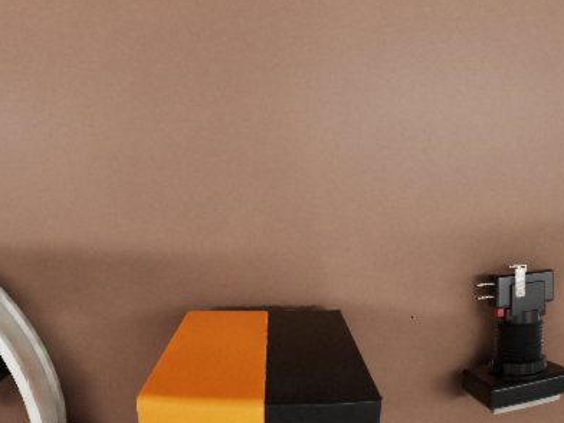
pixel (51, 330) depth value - 19.7 cm
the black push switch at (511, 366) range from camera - 18.0 cm
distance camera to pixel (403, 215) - 19.7 cm
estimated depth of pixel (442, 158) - 19.5 cm
